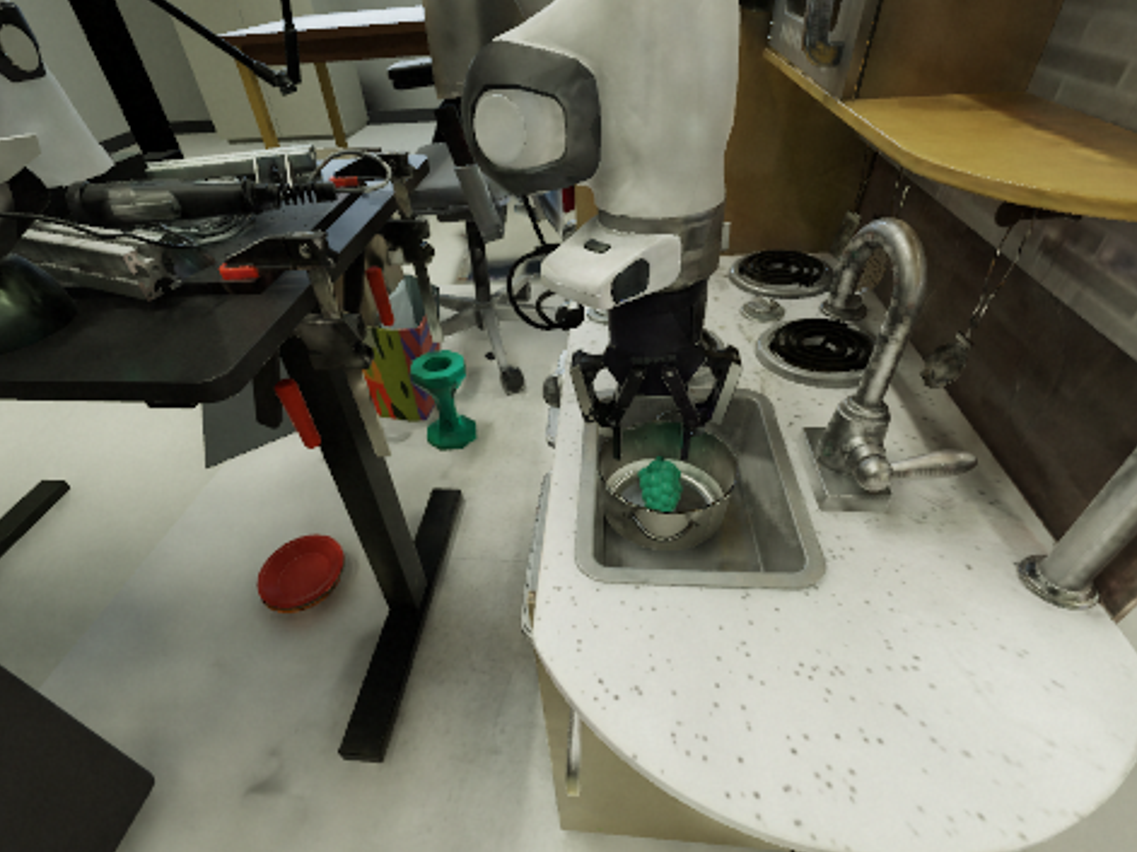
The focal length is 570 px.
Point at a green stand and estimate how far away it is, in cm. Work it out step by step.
Pixel: (447, 377)
Opposite edges: (434, 350), (452, 448)
Apparent size = √((452 - 434)² + (448 - 350)²) = 100 px
Actual size ≈ 24.4 cm
Depth = focal length · actual size / apparent size = 570 · 24.4 / 100 = 139.1 cm
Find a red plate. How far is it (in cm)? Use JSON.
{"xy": [283, 578], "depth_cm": 116.4}
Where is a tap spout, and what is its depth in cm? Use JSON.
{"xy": [882, 365], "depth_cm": 41.3}
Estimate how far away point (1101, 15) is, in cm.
36.6
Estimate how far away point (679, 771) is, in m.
0.33
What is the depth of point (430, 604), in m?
1.12
